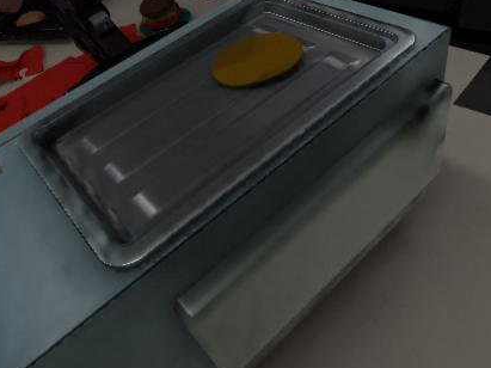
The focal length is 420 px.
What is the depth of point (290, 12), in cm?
33.3
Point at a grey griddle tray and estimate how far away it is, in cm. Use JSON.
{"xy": [126, 178], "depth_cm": 24.5}
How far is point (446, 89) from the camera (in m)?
0.285
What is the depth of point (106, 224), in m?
0.216
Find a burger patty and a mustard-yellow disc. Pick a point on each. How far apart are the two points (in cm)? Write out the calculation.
Burger patty: at (149, 4), depth ≈ 77.4 cm
Mustard-yellow disc: at (261, 55), depth ≈ 29.7 cm
Offset in the image plane ≈ 29.5 cm
Depth offset = 77.4 - 29.7 = 47.7 cm
Distance = √(offset in the image plane² + depth offset²) = √(29.5² + 47.7²) = 56.1 cm
